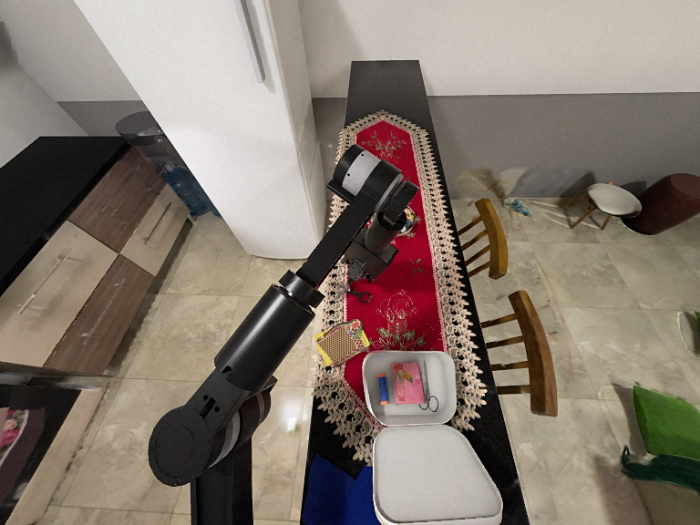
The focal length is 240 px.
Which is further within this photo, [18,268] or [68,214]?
[68,214]

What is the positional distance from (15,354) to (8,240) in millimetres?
531

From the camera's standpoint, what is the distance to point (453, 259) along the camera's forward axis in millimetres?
700

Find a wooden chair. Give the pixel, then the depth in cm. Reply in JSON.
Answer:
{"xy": [499, 266], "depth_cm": 85.1}

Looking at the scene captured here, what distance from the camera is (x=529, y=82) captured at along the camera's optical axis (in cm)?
157.2

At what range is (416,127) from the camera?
1074mm

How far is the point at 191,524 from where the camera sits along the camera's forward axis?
27.7 centimetres

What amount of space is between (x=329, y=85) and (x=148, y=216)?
5.213 ft

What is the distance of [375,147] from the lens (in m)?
0.998

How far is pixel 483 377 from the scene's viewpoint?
53.5 centimetres

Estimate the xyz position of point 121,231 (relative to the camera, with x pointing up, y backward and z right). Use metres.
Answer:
(0.199, -1.544, -1.485)

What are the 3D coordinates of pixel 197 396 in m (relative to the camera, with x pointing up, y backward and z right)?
(-0.149, -0.266, -0.171)

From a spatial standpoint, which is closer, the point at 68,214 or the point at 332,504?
the point at 332,504

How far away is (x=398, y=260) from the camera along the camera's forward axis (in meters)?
0.702

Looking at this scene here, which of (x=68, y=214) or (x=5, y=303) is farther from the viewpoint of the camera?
(x=68, y=214)

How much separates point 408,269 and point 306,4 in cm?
157.5

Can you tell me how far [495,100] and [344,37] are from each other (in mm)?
1057

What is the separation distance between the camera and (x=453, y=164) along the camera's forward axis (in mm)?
2020

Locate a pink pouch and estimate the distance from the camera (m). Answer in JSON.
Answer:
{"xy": [411, 386], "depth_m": 0.511}

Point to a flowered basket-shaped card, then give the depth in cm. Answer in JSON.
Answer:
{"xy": [351, 343], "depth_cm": 57.4}

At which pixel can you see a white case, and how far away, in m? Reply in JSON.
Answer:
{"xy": [427, 489], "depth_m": 0.374}
